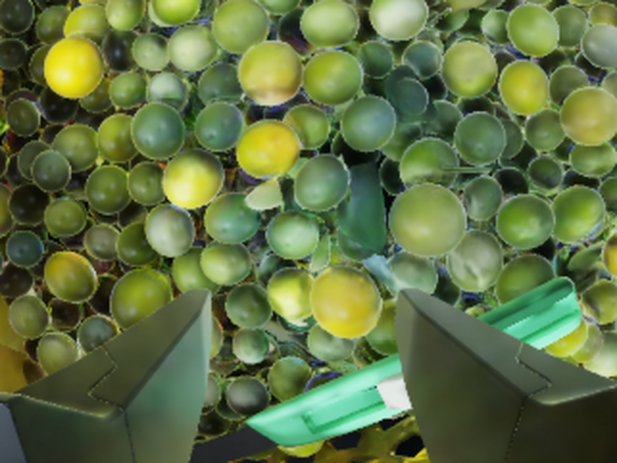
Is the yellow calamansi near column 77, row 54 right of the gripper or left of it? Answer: left
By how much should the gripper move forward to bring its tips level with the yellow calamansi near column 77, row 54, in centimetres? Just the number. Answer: 12
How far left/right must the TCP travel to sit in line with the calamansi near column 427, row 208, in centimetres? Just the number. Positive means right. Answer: 5
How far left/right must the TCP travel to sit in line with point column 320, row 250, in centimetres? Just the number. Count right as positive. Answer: 1
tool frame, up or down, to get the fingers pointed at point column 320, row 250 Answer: down
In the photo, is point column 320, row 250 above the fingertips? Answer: yes
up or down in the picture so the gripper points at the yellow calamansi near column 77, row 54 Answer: up
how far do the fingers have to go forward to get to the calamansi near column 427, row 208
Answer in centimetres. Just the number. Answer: 7
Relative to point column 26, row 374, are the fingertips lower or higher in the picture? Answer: higher
